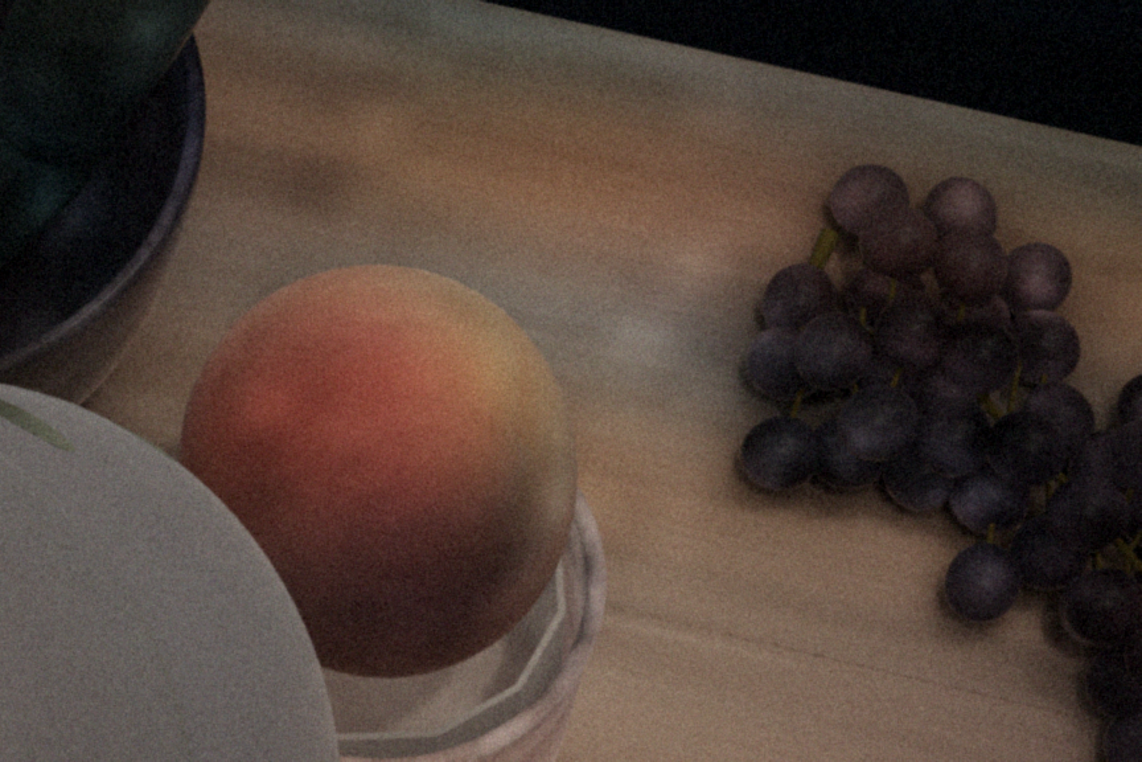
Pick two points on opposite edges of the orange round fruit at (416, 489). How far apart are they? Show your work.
Physical size ~ 7.5 cm
Opposite edges: (278, 289), (512, 628)
Size in the image = sqrt((512 - 278)**2 + (628 - 289)**2) = 412 px
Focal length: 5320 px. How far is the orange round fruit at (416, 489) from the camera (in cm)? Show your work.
Depth = focal length * physical size / size in the image = 5320 * 7.5 / 412 = 96.8 cm
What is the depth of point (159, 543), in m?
0.57
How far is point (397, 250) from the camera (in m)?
1.18
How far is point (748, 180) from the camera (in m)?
1.20
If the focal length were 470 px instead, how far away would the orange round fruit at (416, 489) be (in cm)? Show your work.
Depth = focal length * physical size / size in the image = 470 * 7.5 / 412 = 8.6 cm
